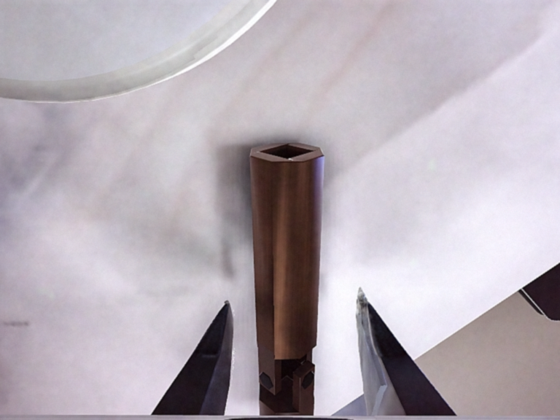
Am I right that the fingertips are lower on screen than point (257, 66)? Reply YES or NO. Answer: YES.
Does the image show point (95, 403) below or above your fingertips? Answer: In the image, point (95, 403) is below the fingertips.
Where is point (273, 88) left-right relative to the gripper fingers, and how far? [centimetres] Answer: 0.6 cm to the left or so.
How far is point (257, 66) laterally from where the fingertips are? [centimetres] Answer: About 1.1 cm to the left.
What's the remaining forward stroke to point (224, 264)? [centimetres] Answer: Point (224, 264) is 1.6 cm ahead.
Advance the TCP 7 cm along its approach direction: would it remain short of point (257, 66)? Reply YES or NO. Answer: NO
